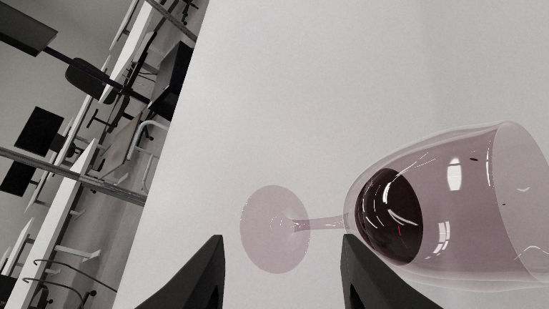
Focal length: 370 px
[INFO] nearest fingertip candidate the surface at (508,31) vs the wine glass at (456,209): the wine glass at (456,209)
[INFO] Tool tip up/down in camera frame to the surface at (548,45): up
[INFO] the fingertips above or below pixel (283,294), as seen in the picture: above
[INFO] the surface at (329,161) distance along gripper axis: 21.8 cm
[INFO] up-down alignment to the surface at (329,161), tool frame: down by 9.4 cm
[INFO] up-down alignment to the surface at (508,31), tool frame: up by 3.3 cm
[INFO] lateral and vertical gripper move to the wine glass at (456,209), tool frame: right by 7.2 cm and down by 1.1 cm
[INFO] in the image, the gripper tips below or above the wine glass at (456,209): below
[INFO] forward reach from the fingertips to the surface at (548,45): 14.6 cm
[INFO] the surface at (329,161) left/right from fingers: right by 5.0 cm
